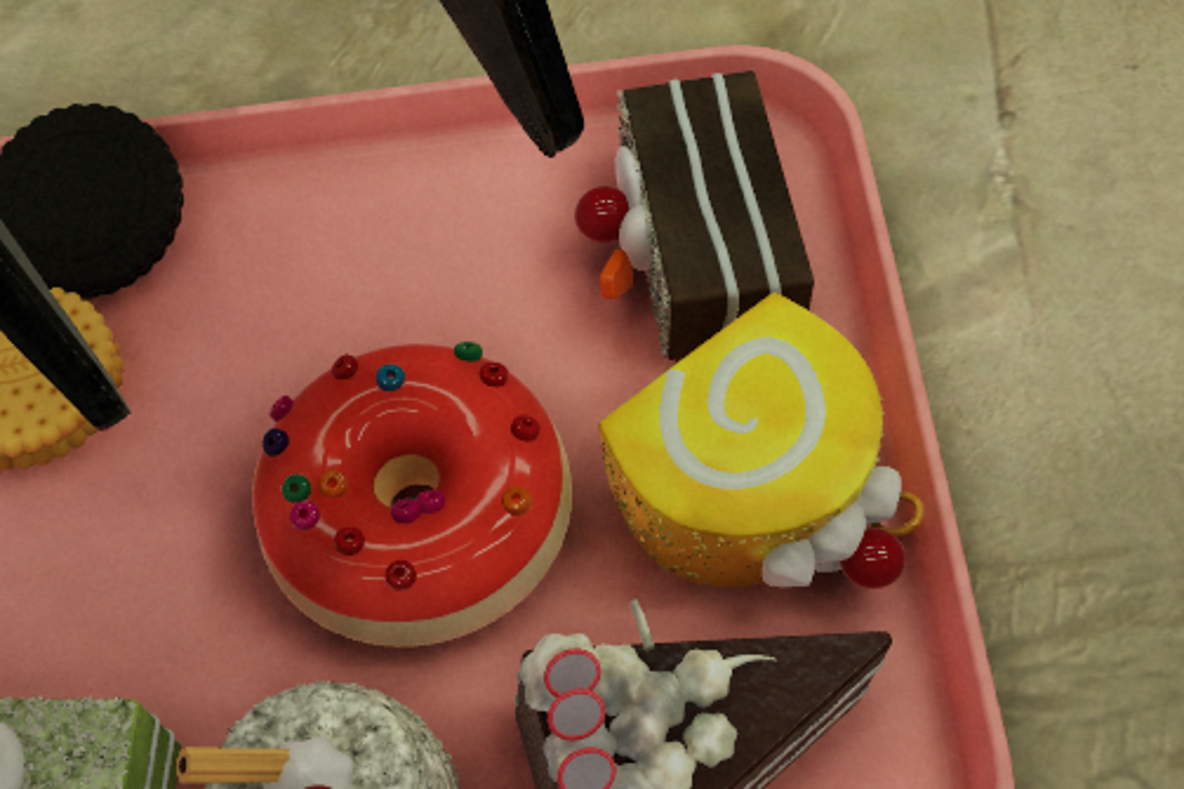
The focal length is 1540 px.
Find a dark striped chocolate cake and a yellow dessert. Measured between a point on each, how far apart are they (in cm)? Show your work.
Dark striped chocolate cake: pixel (676, 189), depth ~ 35.8 cm
Yellow dessert: pixel (733, 451), depth ~ 31.7 cm
Gap in the image plane ~ 6.0 cm
Depth gap = 35.8 - 31.7 = 4.1 cm
Distance = sqrt(gap in the image plane**2 + depth gap**2) = sqrt(6.0**2 + 4.1**2) = 7.3 cm
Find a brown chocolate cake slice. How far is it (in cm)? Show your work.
Pixel: (745, 719)
Edge pixels: (515, 723), (837, 723)
Size in pixels = 837 - 515 = 322 px
Physical size ~ 6.5 cm
Depth = focal length * physical size / size in pixels = 1540 * 6.5 / 322 = 31.1 cm
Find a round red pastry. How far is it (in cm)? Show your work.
Pixel: (314, 441)
Edge pixels: (254, 522), (569, 467)
Size in pixels = sqrt((569 - 254)**2 + (522 - 467)**2) = 320 px
Physical size ~ 6.8 cm
Depth = focal length * physical size / size in pixels = 1540 * 6.8 / 320 = 32.7 cm
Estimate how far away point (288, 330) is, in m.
0.380
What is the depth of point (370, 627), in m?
0.323
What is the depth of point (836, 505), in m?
0.309
